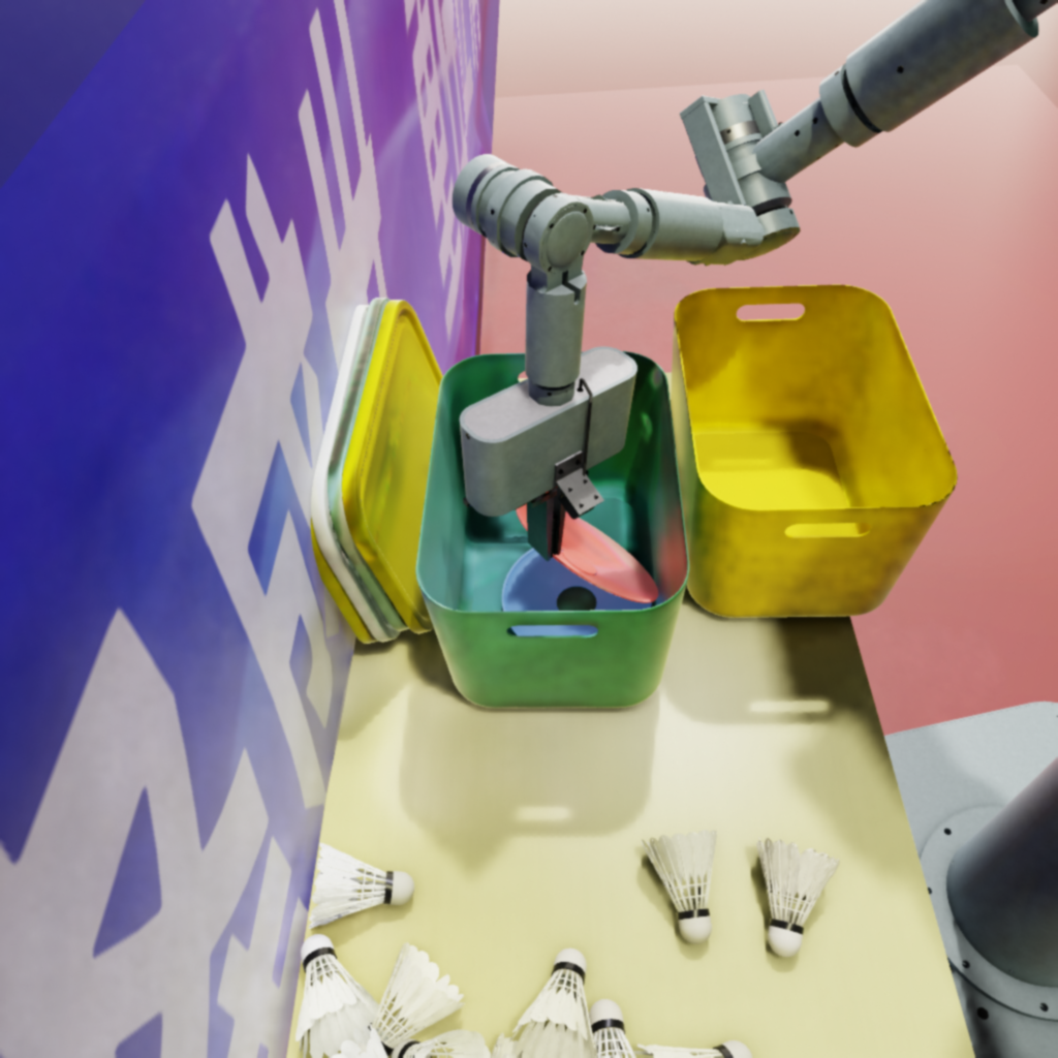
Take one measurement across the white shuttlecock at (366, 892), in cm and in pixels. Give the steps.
Actual span ≈ 8.2 cm
Opposite edges: (315, 885), (410, 898)
Span in pixels = √((410 - 315)² + (898 - 885)²) = 96 px
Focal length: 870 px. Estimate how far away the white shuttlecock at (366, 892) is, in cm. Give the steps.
Distance from the camera = focal length × actual span / span in pixels = 870 × 8.2 / 96 = 74.3 cm
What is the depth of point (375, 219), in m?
1.023
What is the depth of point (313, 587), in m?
0.761
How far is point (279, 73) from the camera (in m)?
0.636
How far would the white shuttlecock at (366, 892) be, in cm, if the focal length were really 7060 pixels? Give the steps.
Distance from the camera = focal length × actual span / span in pixels = 7060 × 8.2 / 96 = 603.0 cm
